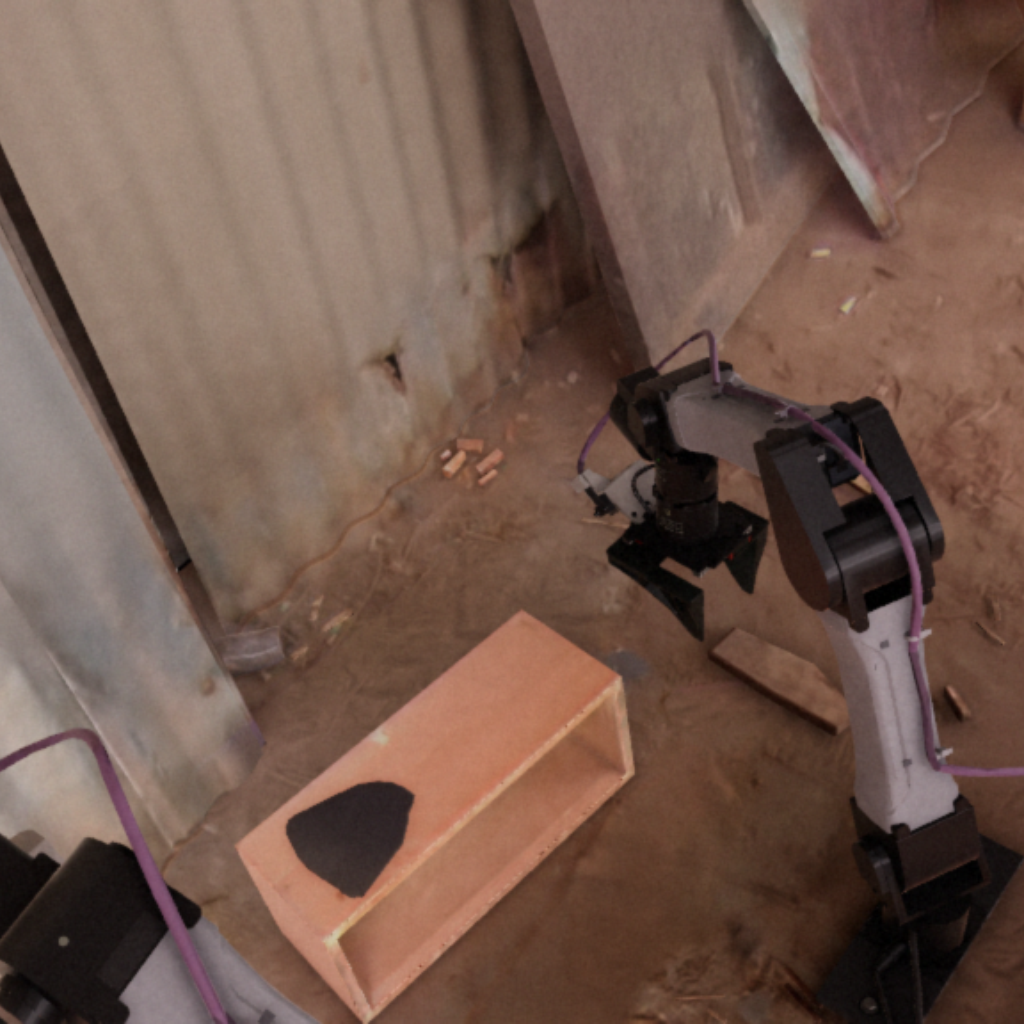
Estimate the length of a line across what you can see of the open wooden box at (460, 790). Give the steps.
Physical size ≈ 36.4 cm
Endpoints: (291, 942), (602, 665)
Size in the image = √((602 − 291)² + (942 − 665)²) = 416 px
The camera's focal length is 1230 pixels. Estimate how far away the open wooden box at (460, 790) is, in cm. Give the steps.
Depth = focal length × physical size / size in the image = 1230 × 36.4 / 416 = 107.6 cm
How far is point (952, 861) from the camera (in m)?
0.937
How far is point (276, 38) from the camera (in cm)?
120.0
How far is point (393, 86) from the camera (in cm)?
133.9
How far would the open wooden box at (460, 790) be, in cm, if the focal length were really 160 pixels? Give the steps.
Depth = focal length × physical size / size in the image = 160 × 36.4 / 416 = 14.0 cm
